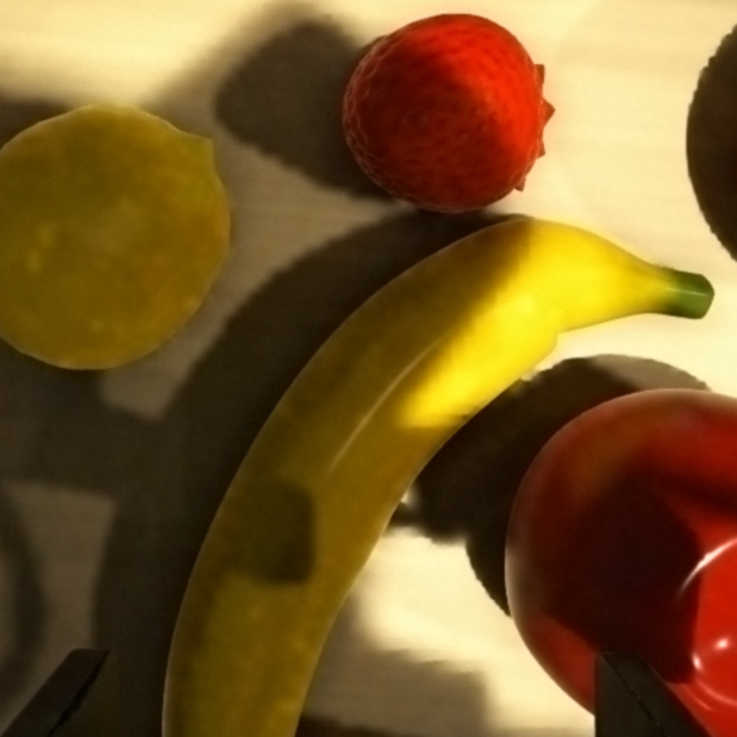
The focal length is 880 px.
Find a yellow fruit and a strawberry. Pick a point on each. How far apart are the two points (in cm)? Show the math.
Yellow fruit: at (59, 280), depth: about 16.9 cm
Strawberry: at (413, 109), depth: about 17.5 cm
Gap in the image plane: about 7.6 cm
Depth gap = 17.5 - 16.9 = 0.6 cm
Straight-line distance = sqrt(gap in the image plane^2 + depth gap^2) = sqrt(7.6^2 + 0.6^2) = 7.6 cm
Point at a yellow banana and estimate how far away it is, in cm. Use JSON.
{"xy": [460, 354], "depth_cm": 18.8}
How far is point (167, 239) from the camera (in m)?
0.173
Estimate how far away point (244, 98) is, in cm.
21.9
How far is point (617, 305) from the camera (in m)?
0.199
